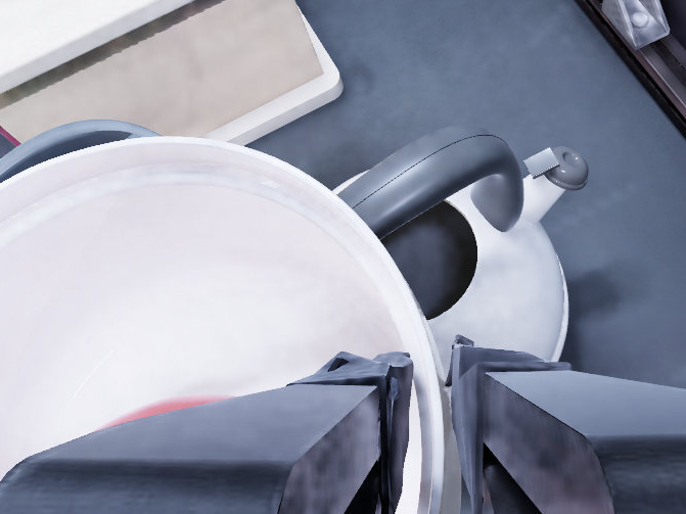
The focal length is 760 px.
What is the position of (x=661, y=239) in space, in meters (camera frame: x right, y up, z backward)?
(0.144, 0.008, -0.328)

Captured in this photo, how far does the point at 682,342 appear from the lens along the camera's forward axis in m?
0.310

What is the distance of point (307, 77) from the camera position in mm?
383

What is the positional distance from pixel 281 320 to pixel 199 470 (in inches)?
5.29

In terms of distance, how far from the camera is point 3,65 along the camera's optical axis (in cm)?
29.5

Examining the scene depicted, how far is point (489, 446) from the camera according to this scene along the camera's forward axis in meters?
0.095

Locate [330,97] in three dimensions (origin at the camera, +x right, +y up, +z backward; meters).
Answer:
(-0.006, 0.083, -0.389)

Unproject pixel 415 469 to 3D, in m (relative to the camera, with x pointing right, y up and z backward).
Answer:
(0.016, -0.046, -0.169)

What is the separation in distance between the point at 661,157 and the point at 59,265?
0.276 m

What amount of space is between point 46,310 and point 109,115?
0.613 feet

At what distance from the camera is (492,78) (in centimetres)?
37.8

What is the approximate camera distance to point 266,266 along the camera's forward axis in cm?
19.0

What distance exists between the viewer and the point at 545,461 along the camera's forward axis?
6.5 cm

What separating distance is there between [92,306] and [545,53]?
10.83 inches

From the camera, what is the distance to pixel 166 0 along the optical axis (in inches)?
11.66

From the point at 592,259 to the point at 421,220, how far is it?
3.16 inches

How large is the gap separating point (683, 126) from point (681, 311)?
0.297ft

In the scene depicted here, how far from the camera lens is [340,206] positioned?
0.131 m
